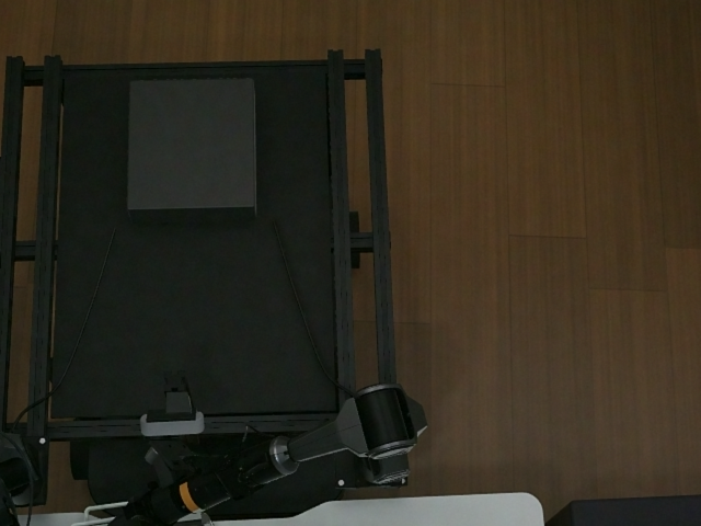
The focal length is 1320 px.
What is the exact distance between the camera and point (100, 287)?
2.395 m

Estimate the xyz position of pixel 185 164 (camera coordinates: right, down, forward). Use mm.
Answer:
(-300, -178, 2403)

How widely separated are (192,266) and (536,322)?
1.086 meters

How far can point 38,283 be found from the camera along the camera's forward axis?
93.29 inches

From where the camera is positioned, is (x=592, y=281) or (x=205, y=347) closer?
(x=205, y=347)

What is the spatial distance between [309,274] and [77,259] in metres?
0.424

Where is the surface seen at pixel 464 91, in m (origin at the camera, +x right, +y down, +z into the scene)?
(0.294, -0.440, 3.395)

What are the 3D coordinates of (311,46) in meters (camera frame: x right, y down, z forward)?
(-0.101, -0.560, 3.425)

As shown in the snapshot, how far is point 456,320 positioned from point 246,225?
89.9cm

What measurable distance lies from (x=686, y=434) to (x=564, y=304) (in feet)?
1.374

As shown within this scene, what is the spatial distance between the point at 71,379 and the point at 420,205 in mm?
1213

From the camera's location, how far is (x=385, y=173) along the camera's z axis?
2.456 metres

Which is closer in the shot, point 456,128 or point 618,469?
point 618,469

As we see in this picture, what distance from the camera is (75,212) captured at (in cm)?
244.2

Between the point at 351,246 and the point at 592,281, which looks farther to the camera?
the point at 592,281

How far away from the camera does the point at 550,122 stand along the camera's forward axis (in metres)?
3.374

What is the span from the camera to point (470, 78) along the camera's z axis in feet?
11.181

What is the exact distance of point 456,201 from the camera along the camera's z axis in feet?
10.810

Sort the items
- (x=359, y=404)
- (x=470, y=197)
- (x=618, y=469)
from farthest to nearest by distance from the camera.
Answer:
1. (x=470, y=197)
2. (x=618, y=469)
3. (x=359, y=404)

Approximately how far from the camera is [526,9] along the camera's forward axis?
11.414ft

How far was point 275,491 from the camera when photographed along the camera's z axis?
112.47 inches

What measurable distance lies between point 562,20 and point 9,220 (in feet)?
5.521

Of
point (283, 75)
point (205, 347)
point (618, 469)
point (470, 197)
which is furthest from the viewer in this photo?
point (470, 197)
